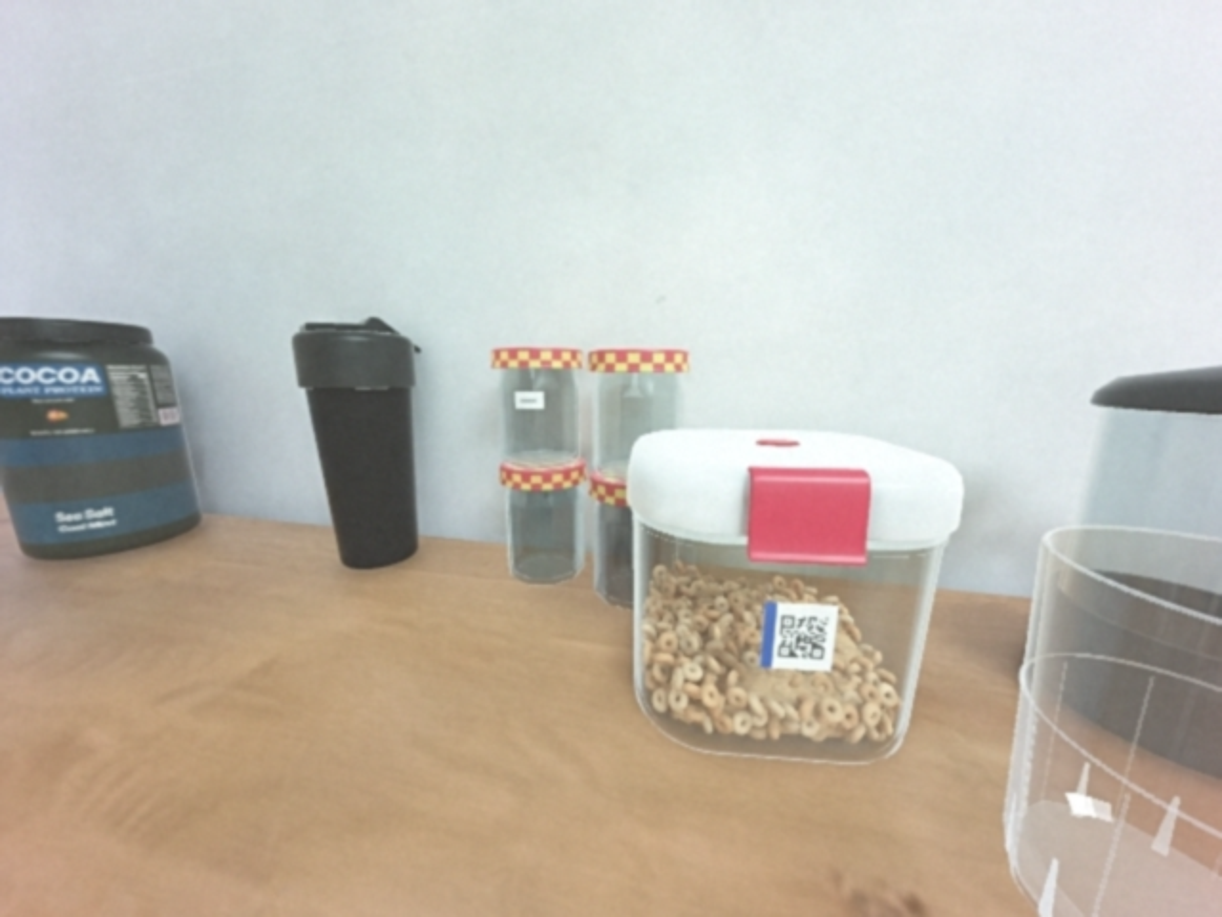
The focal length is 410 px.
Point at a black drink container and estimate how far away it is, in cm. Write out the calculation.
Pixel: (352, 423)
Edges: (359, 388), (366, 568)
Size in the image = √((366 - 359)² + (568 - 388)²) = 180 px
Real size ≈ 16.6 cm
Distance = focal length · real size / size in the image = 410 · 16.6 / 180 = 37.8 cm
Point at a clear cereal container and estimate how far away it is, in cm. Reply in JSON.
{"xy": [749, 568], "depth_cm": 17.5}
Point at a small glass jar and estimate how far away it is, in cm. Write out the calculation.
Pixel: (560, 528)
Edges: (545, 491), (545, 584)
Size in the image = 584 - 491 = 93 px
Real size ≈ 8.2 cm
Distance = focal length · real size / size in the image = 410 · 8.2 / 93 = 36.2 cm
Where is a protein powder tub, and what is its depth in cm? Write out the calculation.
Pixel: (86, 453)
Edges: (101, 342), (101, 555)
Size in the image = 555 - 342 = 213 px
Real size ≈ 20.9 cm
Distance = focal length · real size / size in the image = 410 · 20.9 / 213 = 40.2 cm
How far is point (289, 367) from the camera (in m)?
0.47
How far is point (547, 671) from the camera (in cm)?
25.7
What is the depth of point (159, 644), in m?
0.28
